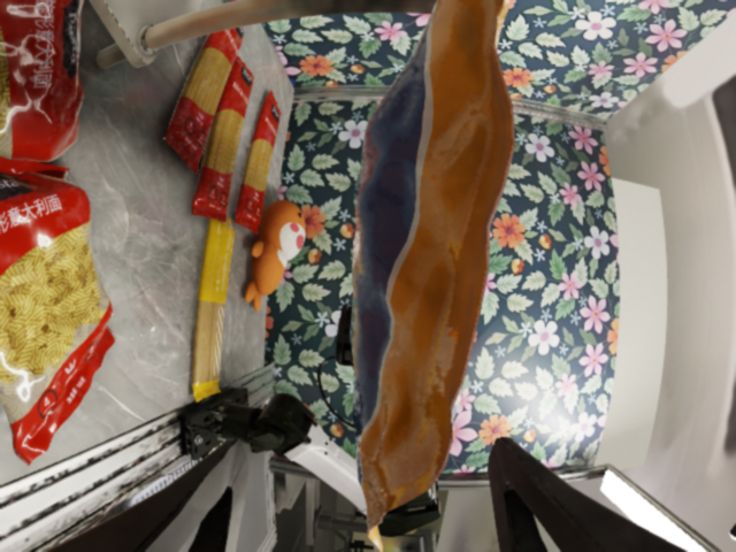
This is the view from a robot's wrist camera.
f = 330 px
Of the red spaghetti pack at x=186, y=119 and the yellow spaghetti bag at x=212, y=368, the one sitting further away is the yellow spaghetti bag.
The distance from the camera to the orange plush toy at x=281, y=240 is twenty-five inches.
Measured from the camera, point x=584, y=215 is thirty inches away.
